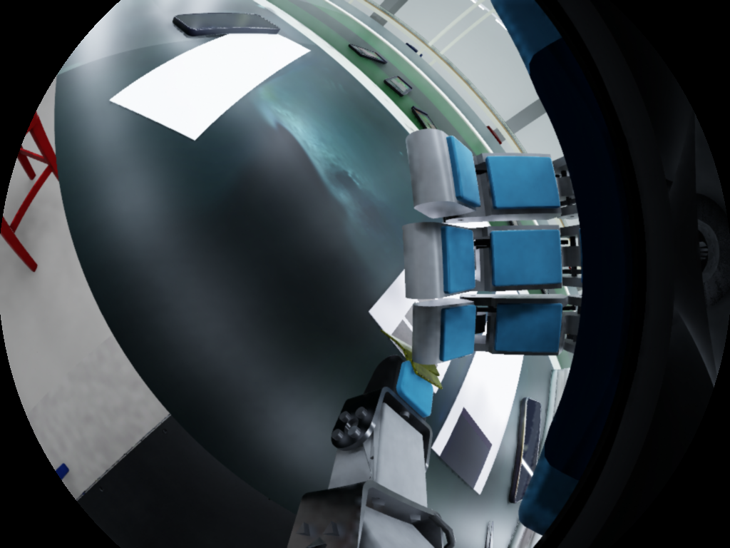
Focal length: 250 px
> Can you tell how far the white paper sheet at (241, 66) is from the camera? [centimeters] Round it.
19 centimeters
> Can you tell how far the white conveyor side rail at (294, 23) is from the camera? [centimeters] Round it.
32 centimeters
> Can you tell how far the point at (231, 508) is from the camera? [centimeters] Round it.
29 centimeters
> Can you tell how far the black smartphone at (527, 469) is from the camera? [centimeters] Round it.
22 centimeters
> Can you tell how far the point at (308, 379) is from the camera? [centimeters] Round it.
14 centimeters
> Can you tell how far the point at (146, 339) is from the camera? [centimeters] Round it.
9 centimeters
